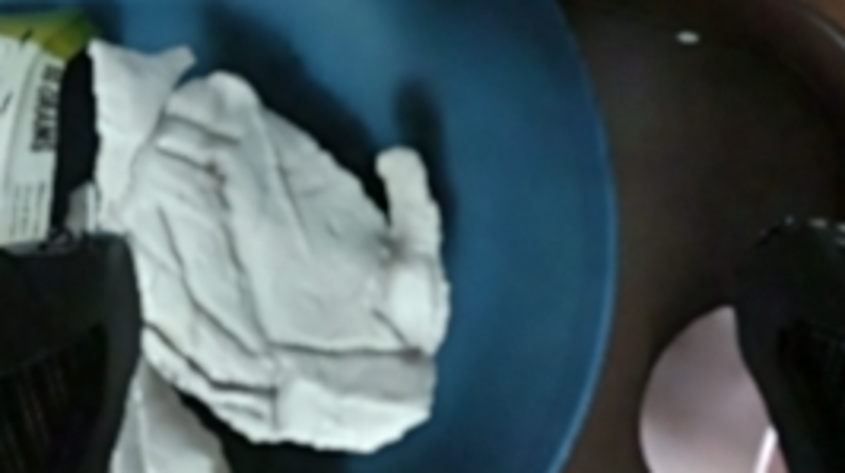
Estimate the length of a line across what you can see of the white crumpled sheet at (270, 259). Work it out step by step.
True size ≈ 7.1 cm
Edges: (270, 111), (270, 438)
Size in pixels = 438 − 111 = 327 px
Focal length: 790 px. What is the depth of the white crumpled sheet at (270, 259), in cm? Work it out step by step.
Depth = focal length × true size ÷ size in pixels = 790 × 7.1 ÷ 327 = 17.2 cm
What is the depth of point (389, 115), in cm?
19.5
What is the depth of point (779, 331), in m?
0.075
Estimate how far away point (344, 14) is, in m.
0.196
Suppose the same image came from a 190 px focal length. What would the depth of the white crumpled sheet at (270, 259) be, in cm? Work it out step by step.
Depth = focal length × true size ÷ size in pixels = 190 × 7.1 ÷ 327 = 4.1 cm
